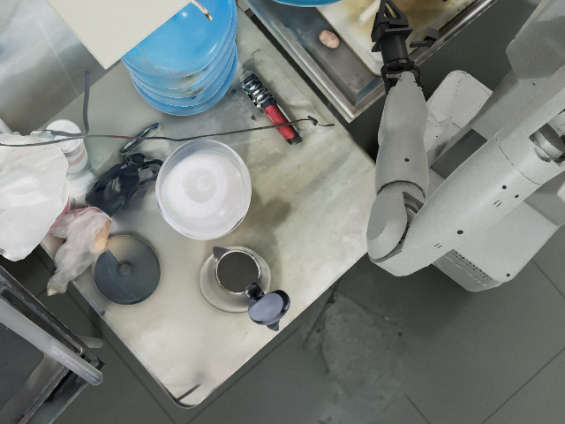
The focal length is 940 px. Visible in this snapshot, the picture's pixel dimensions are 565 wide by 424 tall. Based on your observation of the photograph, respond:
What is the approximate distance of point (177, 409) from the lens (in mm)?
2877

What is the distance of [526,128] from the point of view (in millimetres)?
1481

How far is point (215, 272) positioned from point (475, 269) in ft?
3.183

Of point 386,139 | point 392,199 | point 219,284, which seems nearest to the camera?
point 392,199

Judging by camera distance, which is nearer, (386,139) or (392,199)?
(392,199)

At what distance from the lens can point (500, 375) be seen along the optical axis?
9.715 feet

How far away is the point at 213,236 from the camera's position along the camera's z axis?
6.623 ft

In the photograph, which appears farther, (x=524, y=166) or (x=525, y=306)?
(x=525, y=306)

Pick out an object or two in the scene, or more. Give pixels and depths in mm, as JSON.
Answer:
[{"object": "crumpled plastic bag", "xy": [86, 238], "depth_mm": 2133}, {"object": "steel kettle", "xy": [226, 277], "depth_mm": 2175}]

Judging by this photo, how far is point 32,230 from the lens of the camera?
1958mm

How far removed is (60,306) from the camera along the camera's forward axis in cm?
290.1

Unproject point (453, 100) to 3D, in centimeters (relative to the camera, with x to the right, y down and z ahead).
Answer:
(51.6, -33.8, 282.7)

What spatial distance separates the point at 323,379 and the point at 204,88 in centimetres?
119.8

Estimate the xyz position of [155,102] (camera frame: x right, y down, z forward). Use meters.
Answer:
(-0.295, -0.254, 2.177)

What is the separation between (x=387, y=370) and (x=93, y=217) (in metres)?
1.213

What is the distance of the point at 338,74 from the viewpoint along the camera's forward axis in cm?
217.4

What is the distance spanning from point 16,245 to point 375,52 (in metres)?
0.916

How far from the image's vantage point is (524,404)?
295.2cm
